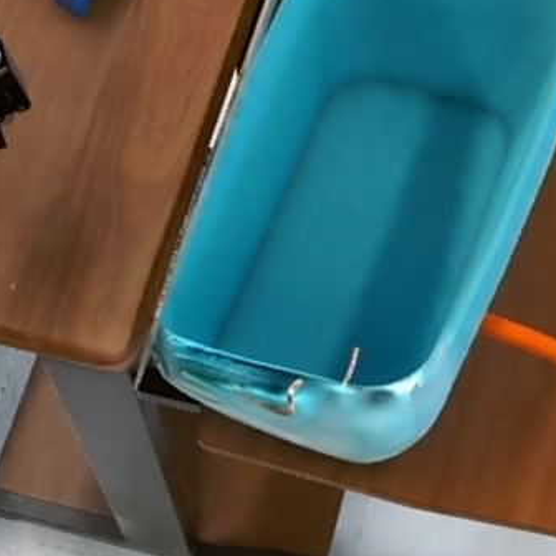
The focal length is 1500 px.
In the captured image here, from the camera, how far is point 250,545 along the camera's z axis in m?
1.744

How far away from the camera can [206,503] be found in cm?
176.7

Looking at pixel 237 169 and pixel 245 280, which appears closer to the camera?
pixel 237 169

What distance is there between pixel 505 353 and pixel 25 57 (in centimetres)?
45.7

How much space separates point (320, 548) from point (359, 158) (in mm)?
601

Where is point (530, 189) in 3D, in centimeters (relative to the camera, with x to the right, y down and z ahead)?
(19.0, -6.7, 112.7)

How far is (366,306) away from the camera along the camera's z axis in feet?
4.093

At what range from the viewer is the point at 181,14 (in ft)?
3.997

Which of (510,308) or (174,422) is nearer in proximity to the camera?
(510,308)

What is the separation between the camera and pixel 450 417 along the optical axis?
47.48 inches

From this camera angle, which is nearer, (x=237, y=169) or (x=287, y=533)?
(x=237, y=169)

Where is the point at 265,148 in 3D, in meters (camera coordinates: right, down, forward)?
(-0.010, -0.106, 1.228)

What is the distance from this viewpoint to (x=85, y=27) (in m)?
1.216

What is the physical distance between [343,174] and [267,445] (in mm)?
251

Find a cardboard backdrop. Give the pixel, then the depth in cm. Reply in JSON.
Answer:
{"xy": [206, 174], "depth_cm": 96.9}

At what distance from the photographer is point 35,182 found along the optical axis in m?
1.155

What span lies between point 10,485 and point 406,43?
786 millimetres

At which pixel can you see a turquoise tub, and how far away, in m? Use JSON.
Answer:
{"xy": [394, 270], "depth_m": 1.261}

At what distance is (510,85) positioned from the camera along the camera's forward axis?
4.229 ft
